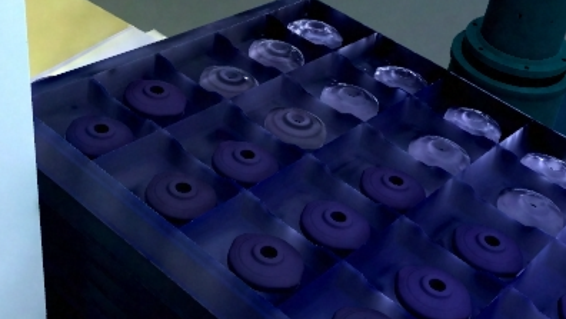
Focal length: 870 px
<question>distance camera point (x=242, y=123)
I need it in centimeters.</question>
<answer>roughly 54.3 cm</answer>
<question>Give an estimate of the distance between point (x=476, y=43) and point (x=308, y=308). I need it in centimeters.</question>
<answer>roughly 73.4 cm</answer>
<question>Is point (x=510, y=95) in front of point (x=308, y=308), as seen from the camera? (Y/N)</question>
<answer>N</answer>
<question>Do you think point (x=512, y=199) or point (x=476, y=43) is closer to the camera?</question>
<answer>point (x=512, y=199)</answer>
